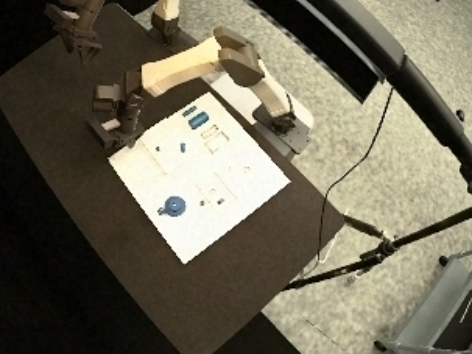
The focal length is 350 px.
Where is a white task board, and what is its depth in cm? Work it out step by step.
Location: (170, 170)
Endpoints: (145, 211), (249, 134)
Size in pixels = sqrt((249 - 145)^2 + (211 - 134)^2) = 129 px
Real size: about 38.3 cm
Depth = focal length * real size / size in pixels = 350 * 38.3 / 129 = 103.9 cm
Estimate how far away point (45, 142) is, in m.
1.05
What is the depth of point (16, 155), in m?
1.84
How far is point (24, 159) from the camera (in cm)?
182.9
